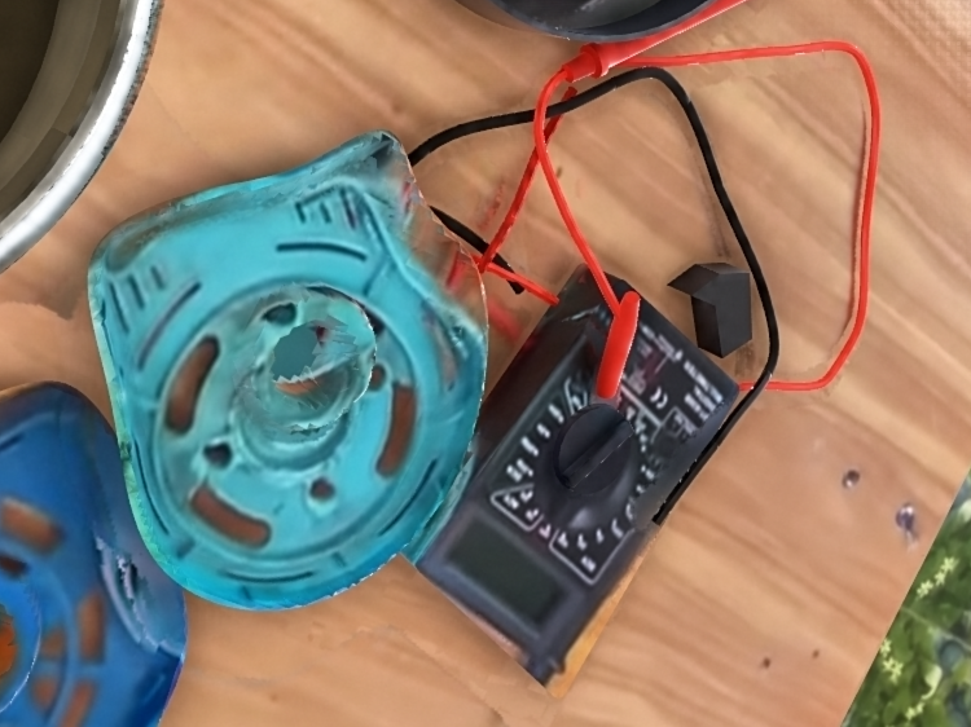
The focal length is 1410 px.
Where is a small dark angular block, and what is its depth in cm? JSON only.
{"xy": [723, 312], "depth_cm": 49.1}
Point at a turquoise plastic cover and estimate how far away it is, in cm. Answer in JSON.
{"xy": [311, 441], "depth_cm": 41.7}
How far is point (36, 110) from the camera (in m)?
0.293
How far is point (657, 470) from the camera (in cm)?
48.1
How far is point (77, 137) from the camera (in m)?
0.161
